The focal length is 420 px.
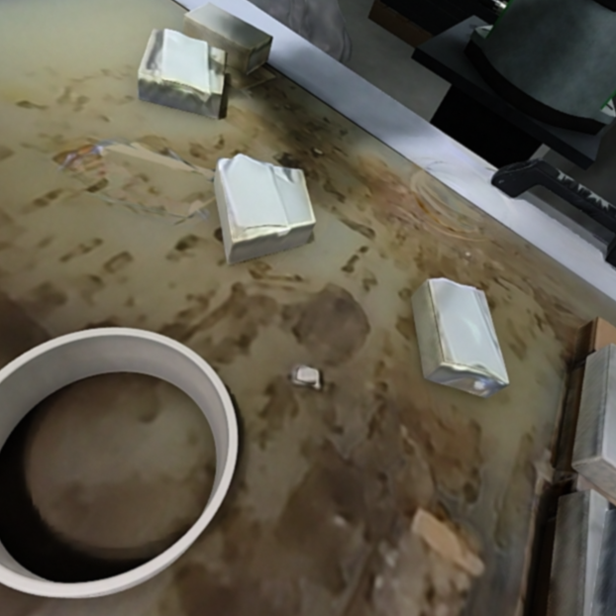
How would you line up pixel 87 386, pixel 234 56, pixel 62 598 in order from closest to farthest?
pixel 62 598 < pixel 87 386 < pixel 234 56

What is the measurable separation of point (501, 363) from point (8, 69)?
1.098 feet

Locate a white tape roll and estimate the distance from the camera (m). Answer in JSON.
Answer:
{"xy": [83, 352], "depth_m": 0.151}

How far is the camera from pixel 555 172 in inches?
14.19

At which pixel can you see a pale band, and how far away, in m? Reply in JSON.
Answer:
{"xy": [177, 66], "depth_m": 0.276}

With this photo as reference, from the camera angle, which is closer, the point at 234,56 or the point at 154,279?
the point at 154,279

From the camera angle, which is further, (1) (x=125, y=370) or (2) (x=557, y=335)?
(2) (x=557, y=335)

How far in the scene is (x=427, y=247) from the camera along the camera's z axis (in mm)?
285

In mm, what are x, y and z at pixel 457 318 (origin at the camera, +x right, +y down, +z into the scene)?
(81, 6, 225)

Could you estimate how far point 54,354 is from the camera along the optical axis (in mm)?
143

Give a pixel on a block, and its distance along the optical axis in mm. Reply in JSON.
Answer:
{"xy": [153, 52], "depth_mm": 279}

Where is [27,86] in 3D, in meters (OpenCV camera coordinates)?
(-0.169, -0.133, 0.251)

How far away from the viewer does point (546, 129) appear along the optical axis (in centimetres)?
44.2

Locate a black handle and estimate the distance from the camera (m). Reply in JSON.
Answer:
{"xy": [515, 174], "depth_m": 0.366}

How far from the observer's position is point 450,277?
275 millimetres

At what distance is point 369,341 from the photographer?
22.4cm

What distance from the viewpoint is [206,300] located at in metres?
0.21

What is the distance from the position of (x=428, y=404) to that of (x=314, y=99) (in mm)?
268

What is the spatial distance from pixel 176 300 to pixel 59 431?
0.07 metres

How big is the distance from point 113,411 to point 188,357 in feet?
0.14

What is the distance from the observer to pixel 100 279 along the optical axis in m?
0.20
